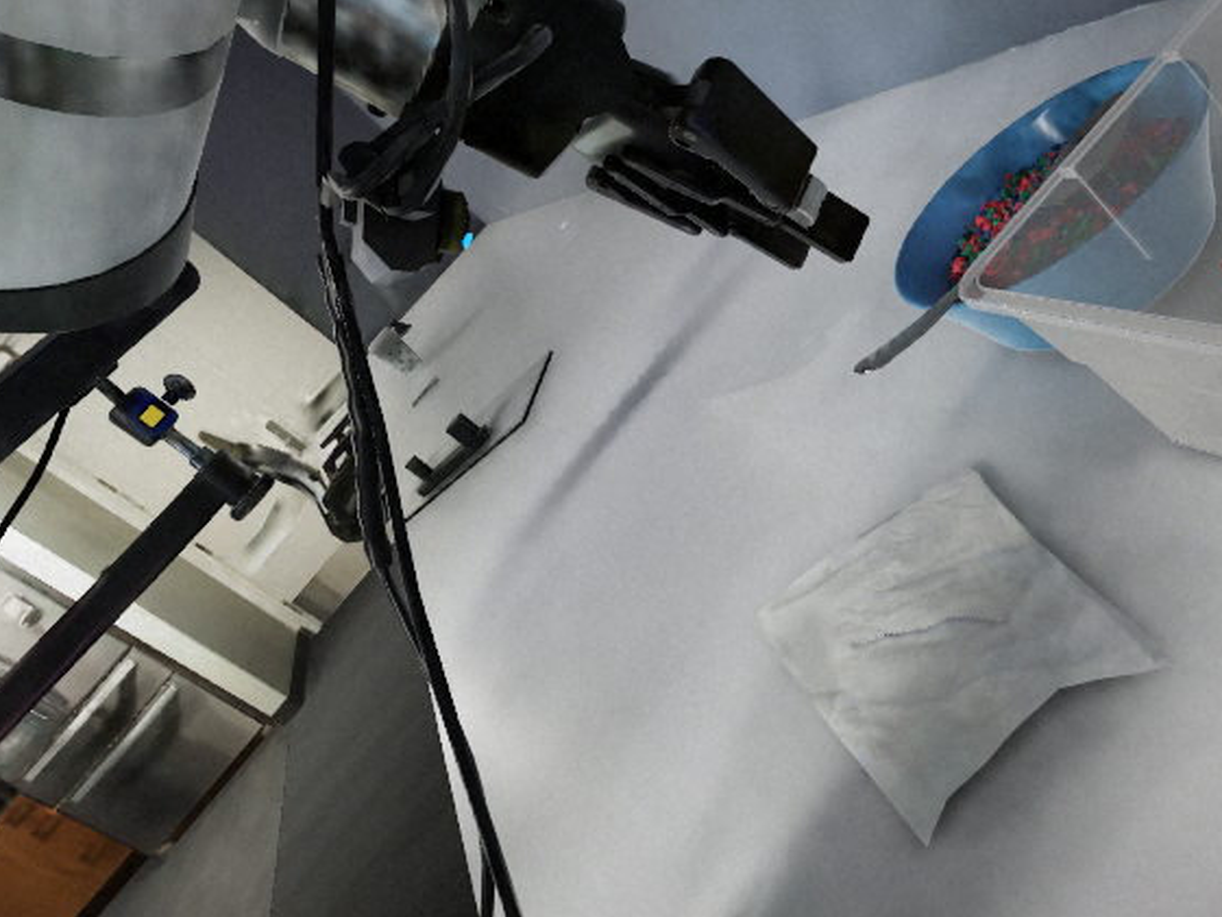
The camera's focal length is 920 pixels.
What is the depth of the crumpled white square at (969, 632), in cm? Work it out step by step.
Real size ≈ 12.3 cm
Opposite edges: (836, 731), (1063, 564)
Apparent size = √((1063 - 836)² + (731 - 564)²) = 282 px
Distance from the camera = focal length × real size / apparent size = 920 × 12.3 / 282 = 40.1 cm
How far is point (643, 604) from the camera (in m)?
0.64
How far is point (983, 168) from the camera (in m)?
0.56
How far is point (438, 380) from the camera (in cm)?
196.7
